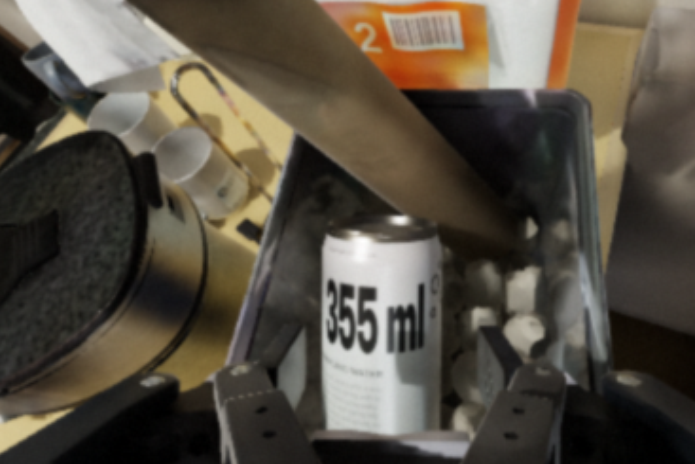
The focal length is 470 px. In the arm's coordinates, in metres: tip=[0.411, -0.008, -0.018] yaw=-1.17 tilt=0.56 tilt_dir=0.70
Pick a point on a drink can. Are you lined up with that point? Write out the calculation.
Drink can: at (396, 364)
Spot straight below the gripper: (411, 370)
Offset right in the image ≈ -0.006 m
Offset up in the image ≈ 0.002 m
Image right, in the arm's axes = (cos(yaw), sin(yaw)) = (cos(-1.17), sin(-1.17)) = (0.390, -0.921)
Image up, in the arm's axes = (-sin(yaw), cos(yaw)) = (0.921, 0.390)
Move = offset right · image right + offset up · image up = -0.006 · (0.390, -0.921) + 0.002 · (0.921, 0.390) = (0.000, 0.006) m
New position = tip + move = (0.411, -0.008) + (0.000, 0.006) = (0.411, -0.002) m
Length of the move = √(0.000² + 0.006²) = 0.006 m
Lined up (within 0.02 m)? 0.006 < 0.02, so yes
